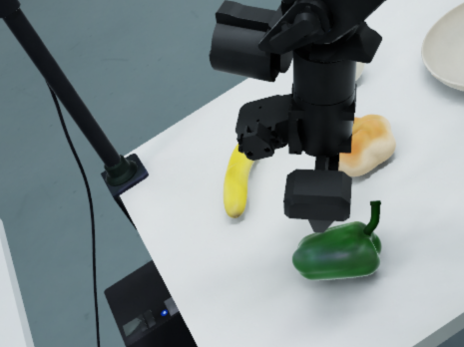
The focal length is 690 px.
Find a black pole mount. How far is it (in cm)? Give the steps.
Position in the image: (125, 170)
Opposite edges: (105, 184), (141, 161)
Span in pixels = √((141 - 105)² + (184 - 161)²) = 43 px
Physical span ≈ 6.6 cm
Distance = focal length · physical span / span in pixels = 690 · 6.6 / 43 = 105.9 cm
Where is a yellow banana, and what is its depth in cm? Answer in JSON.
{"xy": [236, 190], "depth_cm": 92.1}
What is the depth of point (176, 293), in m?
0.875
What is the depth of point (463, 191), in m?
0.808
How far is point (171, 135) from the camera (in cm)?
112.2
